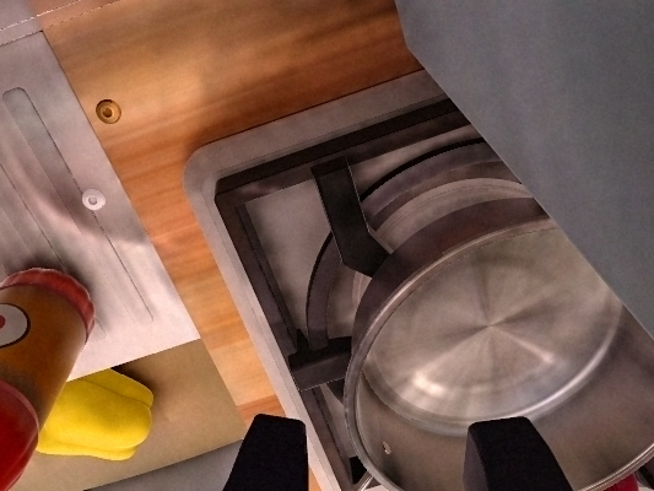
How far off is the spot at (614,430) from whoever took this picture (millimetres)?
167 mm

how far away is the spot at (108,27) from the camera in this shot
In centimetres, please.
15.1 cm

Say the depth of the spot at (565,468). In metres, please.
0.169 m

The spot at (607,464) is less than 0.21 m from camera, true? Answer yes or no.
Yes

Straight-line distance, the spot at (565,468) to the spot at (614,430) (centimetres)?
1.9 cm

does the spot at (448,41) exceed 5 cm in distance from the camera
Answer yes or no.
Yes

